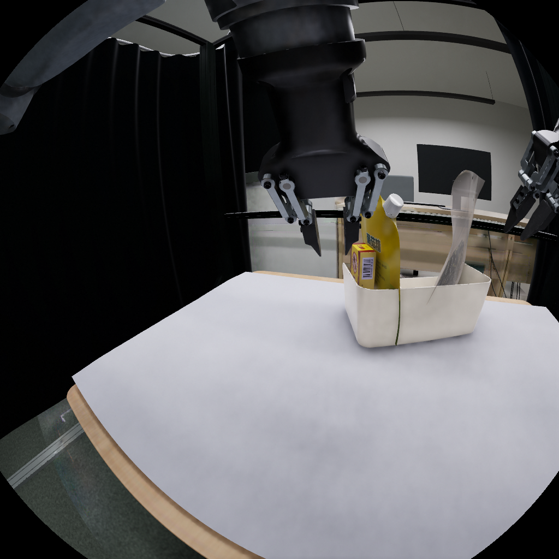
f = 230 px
In this image, the depth of pixel (348, 107) is roughly 0.100m.
In this image, the depth of pixel (218, 174) is roughly 1.355m.
In this image, the depth of the cream divided bin at (441, 313) is roughly 0.267m.
In this image, the depth of pixel (212, 452) is roughly 0.170m.
In this image, the depth of pixel (243, 516) is roughly 0.110m.
In this image, the depth of pixel (355, 441) is roughly 0.171m.
Out of pixel (214, 296) and pixel (495, 354), the one further from the camera is pixel (214, 296).
Pixel (212, 452) and the cream divided bin at (441, 313) are 0.324m apart.
